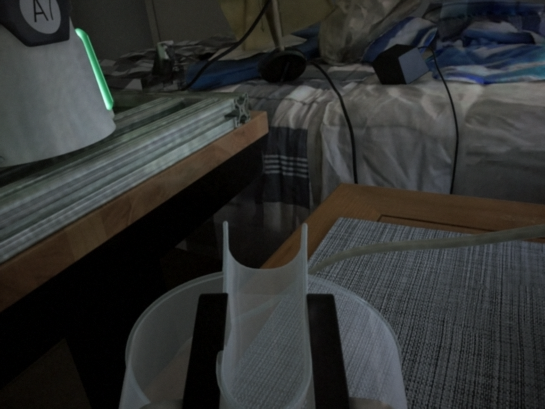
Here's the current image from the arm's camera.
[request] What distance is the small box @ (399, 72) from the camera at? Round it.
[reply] 0.99 m from the camera.
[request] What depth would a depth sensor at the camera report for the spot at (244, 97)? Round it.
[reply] Looks like 0.57 m.
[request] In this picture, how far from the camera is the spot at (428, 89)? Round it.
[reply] Close to 0.94 m.
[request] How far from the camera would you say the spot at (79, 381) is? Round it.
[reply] That's 1.17 m.
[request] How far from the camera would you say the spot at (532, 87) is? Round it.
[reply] It's roughly 0.87 m from the lens.
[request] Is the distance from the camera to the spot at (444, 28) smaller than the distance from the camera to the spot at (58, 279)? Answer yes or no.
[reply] no
